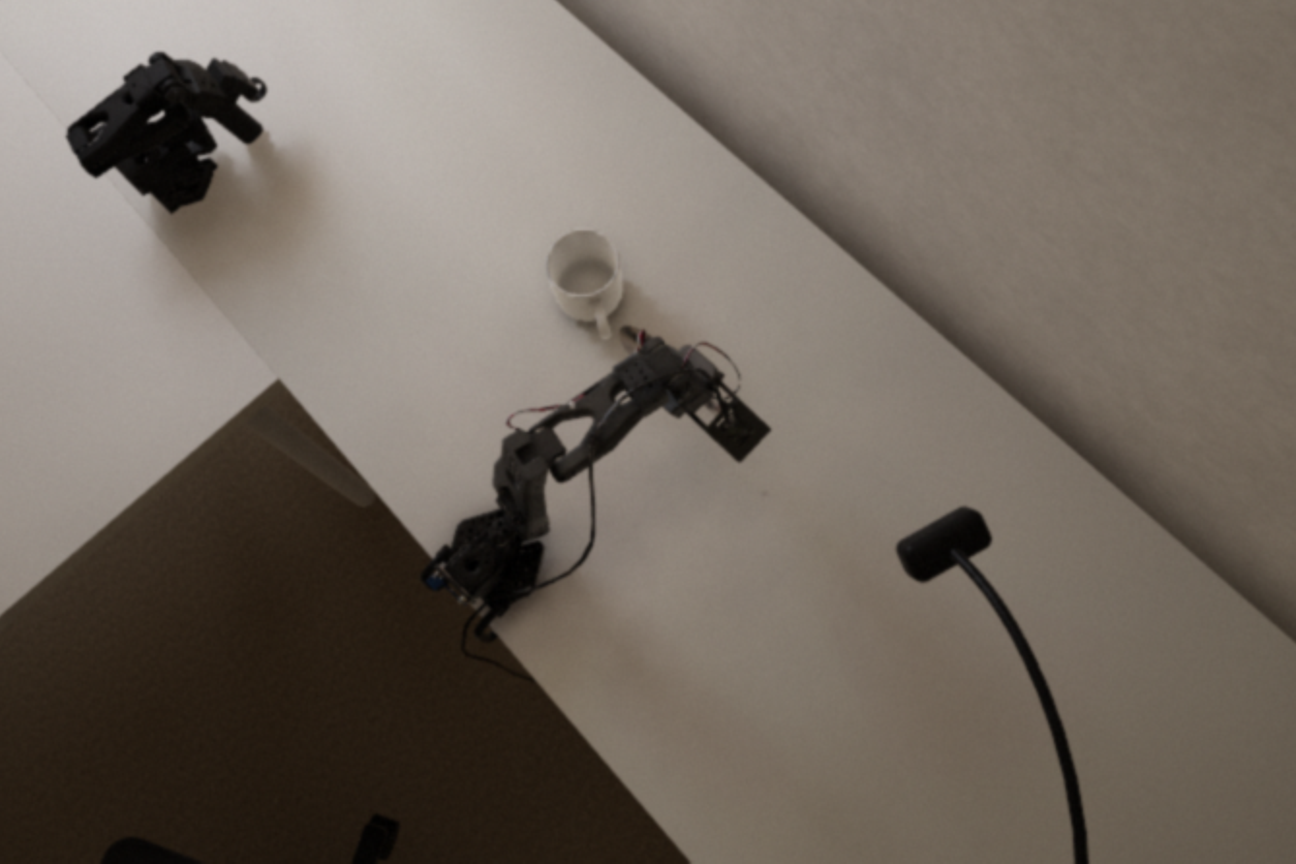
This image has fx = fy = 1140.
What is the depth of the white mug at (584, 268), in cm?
136.1
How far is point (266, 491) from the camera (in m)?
2.10
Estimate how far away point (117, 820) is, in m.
1.92
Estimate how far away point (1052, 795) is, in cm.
113.4
